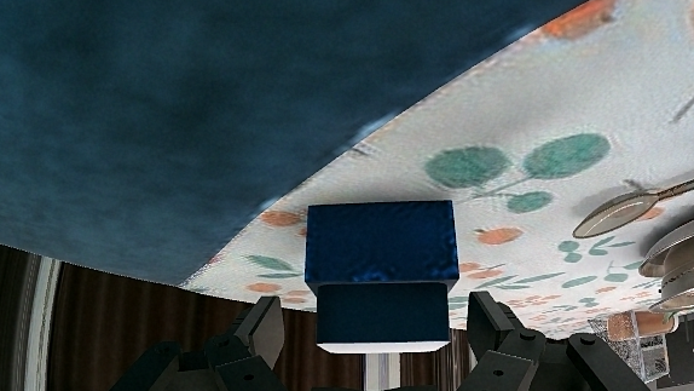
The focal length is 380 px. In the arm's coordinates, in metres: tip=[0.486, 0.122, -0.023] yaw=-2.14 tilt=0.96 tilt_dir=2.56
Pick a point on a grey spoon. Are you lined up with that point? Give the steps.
Grey spoon: pixel (614, 212)
Spot straight below the gripper: (374, 286)
Gap right in the image ≈ 0.125 m
Gap up in the image ≈ 0.000 m
Image right, in the arm's axes = (cos(yaw), sin(yaw)) = (cos(-2.14), sin(-2.14)) = (-0.539, -0.842)
Image up, in the arm's axes = (-sin(yaw), cos(yaw)) = (0.842, -0.539)
Move = gap right × image right + gap up × image up = 0.125 × (-0.539, -0.842) + 0.000 × (0.842, -0.539) = (-0.067, -0.105) m
Goal = tip + move = (0.486, 0.122) + (-0.067, -0.105) = (0.419, 0.017) m
Distance to move = √((-0.067)² + (-0.105)²) = 0.125 m
Lined up (within 0.02 m)? 0.125 ≥ 0.02, so no
